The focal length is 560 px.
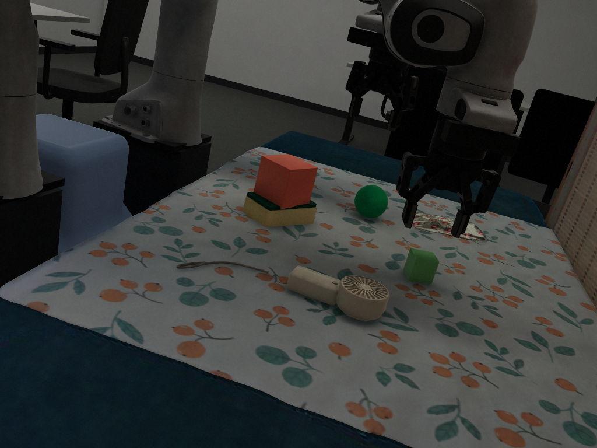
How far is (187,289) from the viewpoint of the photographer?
0.671 metres

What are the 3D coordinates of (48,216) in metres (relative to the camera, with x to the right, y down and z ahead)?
(-0.382, -0.012, 0.861)

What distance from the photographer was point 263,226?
35.78 inches

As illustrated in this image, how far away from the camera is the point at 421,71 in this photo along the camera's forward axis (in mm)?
2140

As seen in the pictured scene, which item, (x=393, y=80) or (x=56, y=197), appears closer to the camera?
(x=56, y=197)

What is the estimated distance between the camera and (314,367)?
0.582 m

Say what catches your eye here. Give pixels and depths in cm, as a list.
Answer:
- green ball (364, 203): 103.6 cm
- small light green cube (423, 267): 82.9 cm
- orange cube block (277, 178): 90.6 cm
- beige mini fan (372, 303): 67.7 cm

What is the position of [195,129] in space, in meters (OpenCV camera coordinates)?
(-0.228, -0.209, 1.244)

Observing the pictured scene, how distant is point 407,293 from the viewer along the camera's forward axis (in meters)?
0.797

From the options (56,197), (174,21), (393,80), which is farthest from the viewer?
(174,21)

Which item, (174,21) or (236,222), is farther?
(174,21)

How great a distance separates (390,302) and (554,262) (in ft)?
1.556

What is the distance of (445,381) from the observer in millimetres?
611

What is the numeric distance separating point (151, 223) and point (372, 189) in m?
0.418

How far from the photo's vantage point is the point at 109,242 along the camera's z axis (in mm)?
738

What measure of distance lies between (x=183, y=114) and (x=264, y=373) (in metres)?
0.788

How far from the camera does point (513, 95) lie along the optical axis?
2002 mm

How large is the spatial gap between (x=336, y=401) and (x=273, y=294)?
199 millimetres
